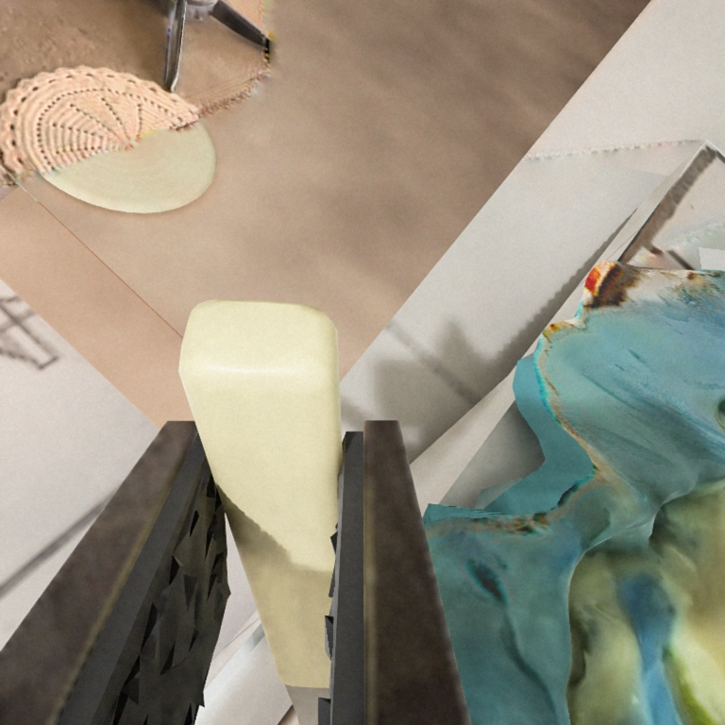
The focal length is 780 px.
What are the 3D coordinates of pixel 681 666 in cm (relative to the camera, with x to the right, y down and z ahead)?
(11.2, 10.7, 27.2)

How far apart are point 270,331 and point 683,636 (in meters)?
0.262

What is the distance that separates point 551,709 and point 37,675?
213 mm

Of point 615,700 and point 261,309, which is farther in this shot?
point 615,700

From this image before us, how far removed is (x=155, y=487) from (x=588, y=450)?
0.234 m

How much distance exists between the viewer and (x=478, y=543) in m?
0.258

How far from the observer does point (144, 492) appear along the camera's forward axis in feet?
0.236

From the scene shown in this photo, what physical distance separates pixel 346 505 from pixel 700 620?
9.99 inches

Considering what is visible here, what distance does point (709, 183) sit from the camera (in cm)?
55.6

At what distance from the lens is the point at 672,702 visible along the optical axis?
263 mm

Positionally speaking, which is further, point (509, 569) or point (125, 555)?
point (509, 569)

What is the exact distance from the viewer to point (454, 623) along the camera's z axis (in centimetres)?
24.4

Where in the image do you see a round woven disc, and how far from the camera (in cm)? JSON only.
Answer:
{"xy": [94, 145], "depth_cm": 144.8}

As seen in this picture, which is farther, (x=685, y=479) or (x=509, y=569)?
(x=685, y=479)

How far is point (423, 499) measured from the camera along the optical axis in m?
0.340

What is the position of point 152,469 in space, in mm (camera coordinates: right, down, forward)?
(-21, 11, 76)

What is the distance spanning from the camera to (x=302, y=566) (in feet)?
0.315

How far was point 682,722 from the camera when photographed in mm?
260
